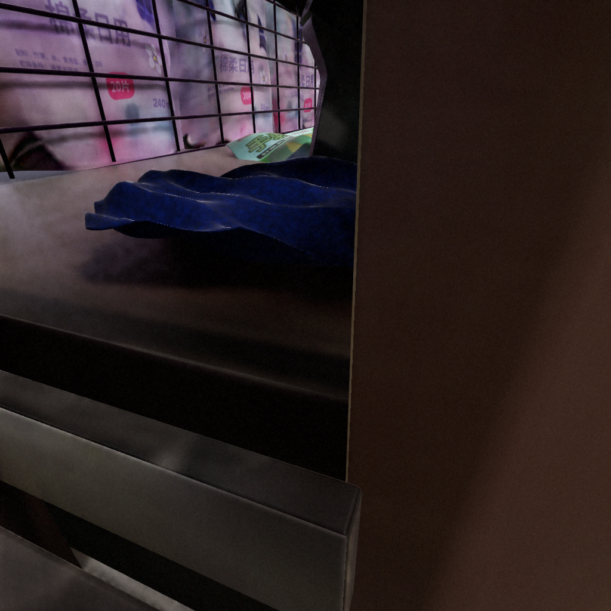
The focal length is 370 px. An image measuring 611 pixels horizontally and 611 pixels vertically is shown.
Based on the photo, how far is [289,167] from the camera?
0.148 m

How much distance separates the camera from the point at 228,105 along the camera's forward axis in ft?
1.660

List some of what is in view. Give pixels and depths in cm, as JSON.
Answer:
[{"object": "dark blue cloth", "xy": [264, 215], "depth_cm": 11.1}]

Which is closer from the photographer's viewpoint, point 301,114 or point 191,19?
point 191,19

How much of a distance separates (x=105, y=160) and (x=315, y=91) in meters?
0.575

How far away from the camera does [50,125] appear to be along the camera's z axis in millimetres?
282

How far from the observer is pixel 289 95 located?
0.674 m

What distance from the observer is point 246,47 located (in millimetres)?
519

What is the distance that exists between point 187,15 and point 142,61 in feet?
0.370

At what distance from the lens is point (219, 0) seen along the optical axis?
455 mm

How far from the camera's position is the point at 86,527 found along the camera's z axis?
16.2 centimetres

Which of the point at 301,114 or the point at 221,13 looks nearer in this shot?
the point at 221,13

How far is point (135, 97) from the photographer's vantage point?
0.359 m

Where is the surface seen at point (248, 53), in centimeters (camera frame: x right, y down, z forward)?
(-8.0, -35.2, 51.5)

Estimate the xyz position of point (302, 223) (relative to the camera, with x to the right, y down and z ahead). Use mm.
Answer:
(-1, -24, 110)

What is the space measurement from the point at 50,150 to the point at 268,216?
282 mm

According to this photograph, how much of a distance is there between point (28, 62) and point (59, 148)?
0.191 ft
